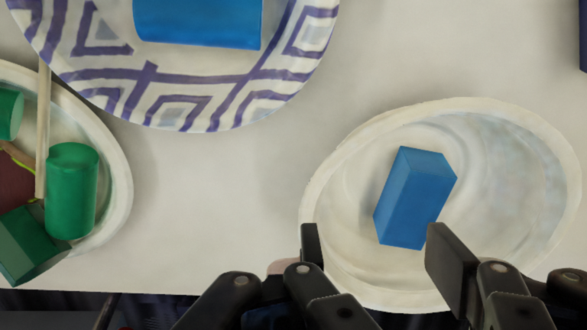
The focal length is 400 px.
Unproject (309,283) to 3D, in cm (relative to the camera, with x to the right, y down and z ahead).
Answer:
(0.4, 3.4, 11.2)

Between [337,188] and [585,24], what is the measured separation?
0.168 m

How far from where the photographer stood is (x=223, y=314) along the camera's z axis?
0.099 m

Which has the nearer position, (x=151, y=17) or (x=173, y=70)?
(x=151, y=17)

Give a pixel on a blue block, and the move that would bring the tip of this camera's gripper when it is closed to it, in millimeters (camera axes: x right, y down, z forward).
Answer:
(419,203), offset (45, -9, 75)

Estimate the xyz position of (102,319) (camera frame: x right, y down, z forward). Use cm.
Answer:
(-16.1, 13.0, 33.3)

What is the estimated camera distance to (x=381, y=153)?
10.25 inches

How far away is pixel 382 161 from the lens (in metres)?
0.263

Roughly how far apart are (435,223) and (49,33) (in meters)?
0.194

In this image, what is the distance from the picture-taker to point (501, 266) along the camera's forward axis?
0.394ft

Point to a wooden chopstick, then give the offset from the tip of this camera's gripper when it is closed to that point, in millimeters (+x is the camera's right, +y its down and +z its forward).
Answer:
(46, 92), offset (-167, -72, 46)

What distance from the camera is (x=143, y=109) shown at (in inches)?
8.17

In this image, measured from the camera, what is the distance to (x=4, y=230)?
0.818 feet

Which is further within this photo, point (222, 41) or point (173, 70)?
point (173, 70)

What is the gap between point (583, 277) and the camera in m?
0.115

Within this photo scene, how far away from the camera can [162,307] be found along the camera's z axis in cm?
150.8

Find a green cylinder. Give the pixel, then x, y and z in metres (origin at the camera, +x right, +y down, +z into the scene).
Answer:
(73,189), at (-0.134, 0.015, 0.241)

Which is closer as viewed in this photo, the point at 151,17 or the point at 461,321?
the point at 151,17

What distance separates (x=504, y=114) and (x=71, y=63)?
0.208 metres

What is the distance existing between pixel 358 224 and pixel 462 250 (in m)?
0.151
